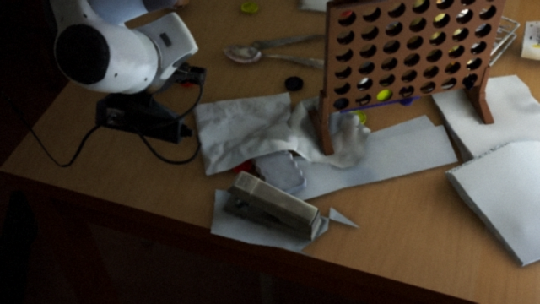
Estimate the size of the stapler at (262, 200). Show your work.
Actual span ≈ 13.9 cm
Edge pixels: (227, 188), (321, 222)
Apparent span = √((321 - 227)² + (222 - 188)²) = 100 px
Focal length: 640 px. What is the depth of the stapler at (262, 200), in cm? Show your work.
Depth = focal length × actual span / apparent span = 640 × 13.9 / 100 = 89.0 cm
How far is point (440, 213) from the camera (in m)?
0.919
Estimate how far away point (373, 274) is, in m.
0.857
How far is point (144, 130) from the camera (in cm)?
94.1
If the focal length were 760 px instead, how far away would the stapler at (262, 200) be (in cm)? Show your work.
Depth = focal length × actual span / apparent span = 760 × 13.9 / 100 = 105.6 cm
